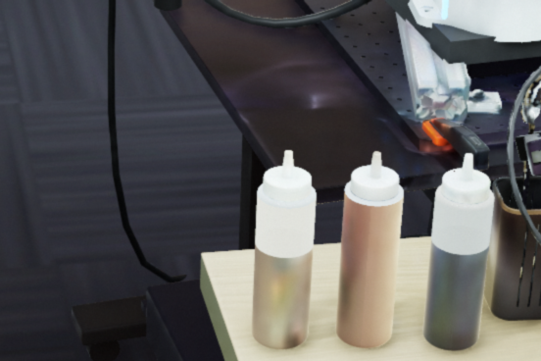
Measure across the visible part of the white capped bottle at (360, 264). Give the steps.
Physical size ≈ 4.8 cm
Endpoints: (340, 263), (397, 267)
Apparent size = √((397 - 340)² + (267 - 263)²) = 57 px
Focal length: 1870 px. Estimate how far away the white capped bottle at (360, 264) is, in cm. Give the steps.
Depth = focal length · physical size / apparent size = 1870 · 4.8 / 57 = 157.5 cm
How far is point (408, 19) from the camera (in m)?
1.93
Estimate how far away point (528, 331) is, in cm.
160.5
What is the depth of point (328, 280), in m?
1.67
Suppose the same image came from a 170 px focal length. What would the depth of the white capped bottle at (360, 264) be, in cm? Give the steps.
Depth = focal length · physical size / apparent size = 170 · 4.8 / 57 = 14.3 cm
